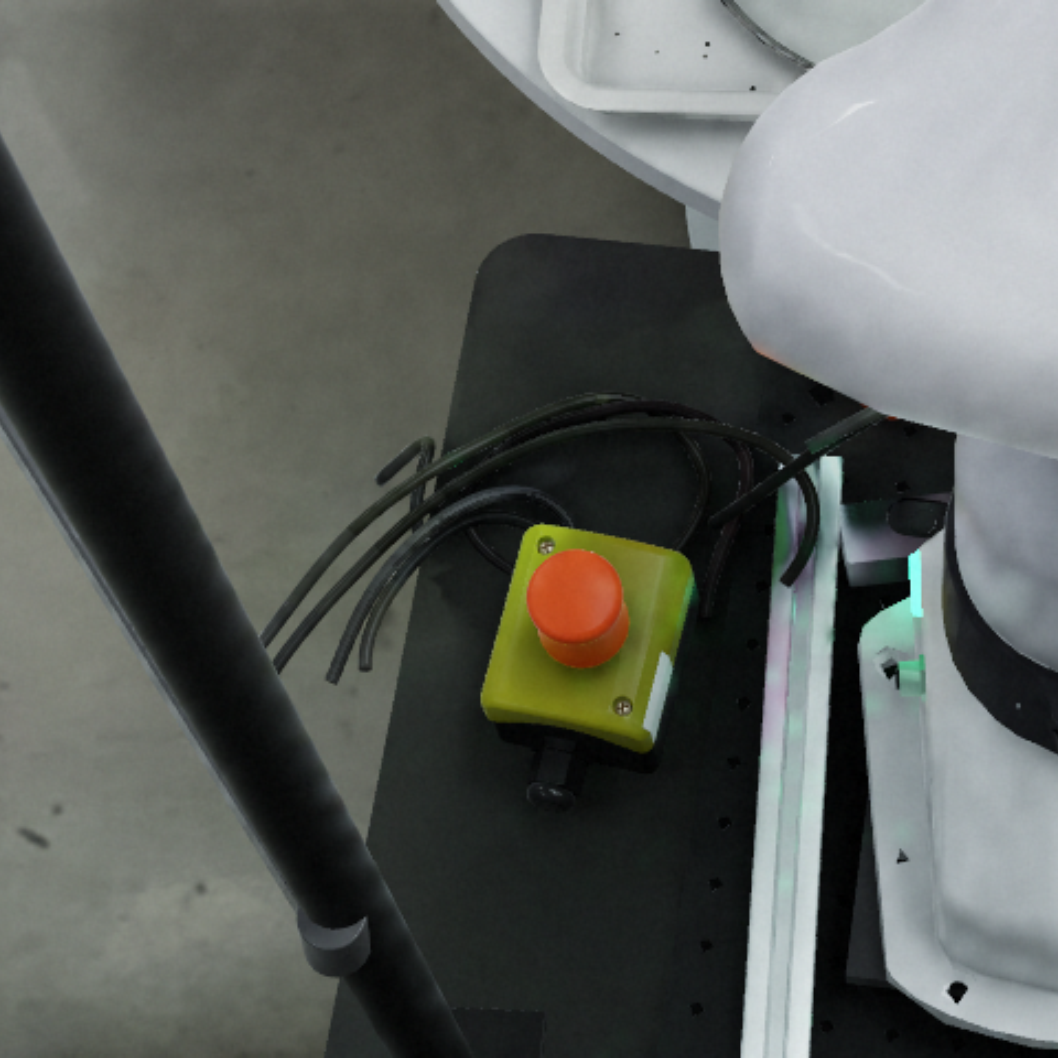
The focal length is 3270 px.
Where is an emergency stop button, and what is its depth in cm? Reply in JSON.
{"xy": [587, 594], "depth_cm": 126.5}
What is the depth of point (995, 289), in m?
0.940
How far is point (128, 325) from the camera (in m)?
2.423
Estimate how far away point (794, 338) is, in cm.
97.7
